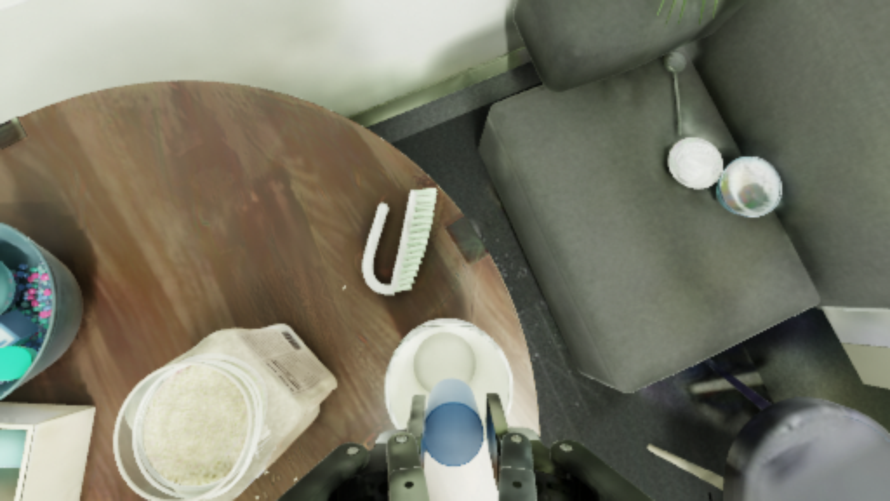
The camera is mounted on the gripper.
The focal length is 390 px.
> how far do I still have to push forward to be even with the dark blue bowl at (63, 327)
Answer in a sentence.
Counting only the direction the gripper points, the dark blue bowl at (63, 327) is ahead of the jaw tips by 157mm.
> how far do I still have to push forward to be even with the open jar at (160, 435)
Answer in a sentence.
Counting only the direction the gripper points, the open jar at (160, 435) is ahead of the jaw tips by 67mm.
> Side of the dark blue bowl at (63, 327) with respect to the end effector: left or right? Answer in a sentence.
Relative to the end effector, the dark blue bowl at (63, 327) falls on the left.
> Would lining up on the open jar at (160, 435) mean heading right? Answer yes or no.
No
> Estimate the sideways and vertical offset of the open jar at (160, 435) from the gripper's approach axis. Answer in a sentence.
The in-plane displacement from the gripper axis to the open jar at (160, 435) amounts to 204mm left and 55mm down.
